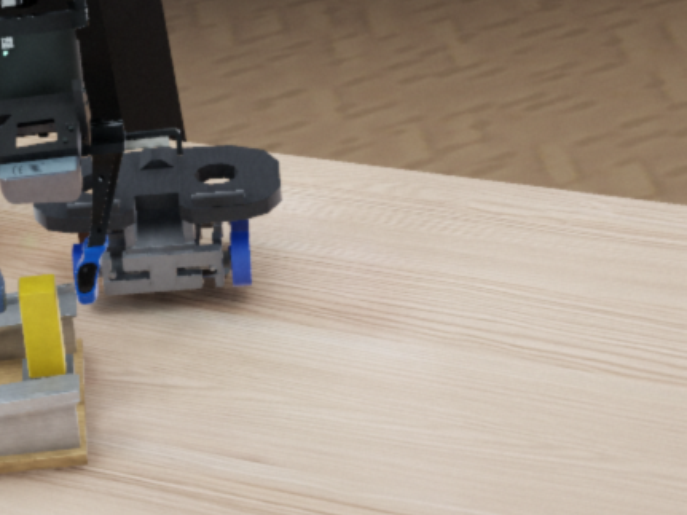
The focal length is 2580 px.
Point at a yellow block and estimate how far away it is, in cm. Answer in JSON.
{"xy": [45, 290], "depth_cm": 137.4}
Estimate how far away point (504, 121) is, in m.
3.337
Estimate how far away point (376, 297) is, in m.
1.489
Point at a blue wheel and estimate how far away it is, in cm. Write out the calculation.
Location: (236, 260)
Edges: (234, 231), (238, 286)
Size in pixels = √((238 − 234)² + (286 − 231)²) = 55 px
True size ≈ 3.2 cm
Distance = focal length × true size ÷ size in pixels = 2580 × 3.2 ÷ 55 = 150.1 cm
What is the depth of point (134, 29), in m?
1.814
